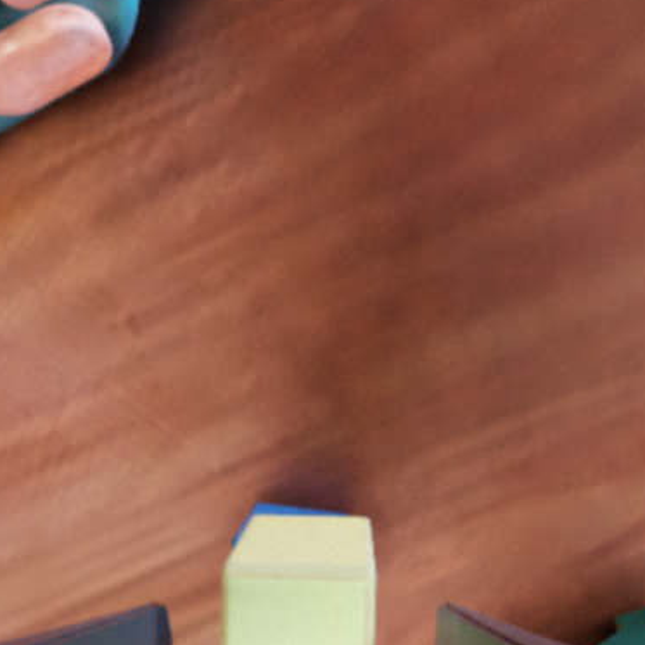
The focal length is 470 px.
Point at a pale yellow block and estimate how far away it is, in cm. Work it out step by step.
Pixel: (277, 593)
Endpoints: (219, 622), (375, 625)
Size in pixels = √((375 - 219)² + (625 - 622)²) = 156 px
Physical size ≈ 2.8 cm
Distance = focal length · physical size / size in pixels = 470 · 2.8 / 156 = 8.4 cm
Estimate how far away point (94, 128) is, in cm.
14.4
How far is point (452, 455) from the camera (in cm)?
14.4
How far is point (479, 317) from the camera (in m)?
0.143
